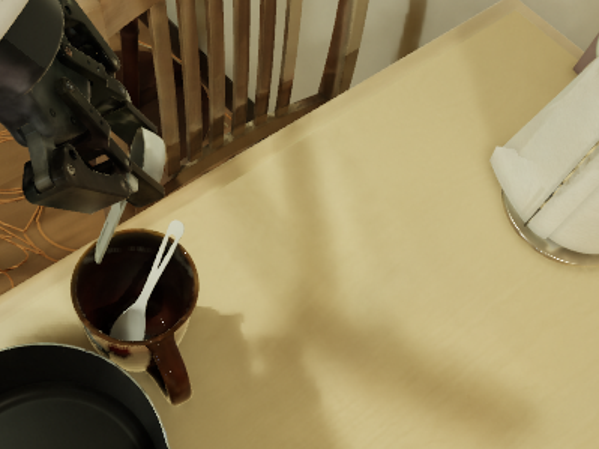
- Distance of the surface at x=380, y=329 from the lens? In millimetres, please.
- about 723 mm
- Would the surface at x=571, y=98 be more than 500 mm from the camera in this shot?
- yep
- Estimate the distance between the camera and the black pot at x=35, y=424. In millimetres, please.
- about 609 mm
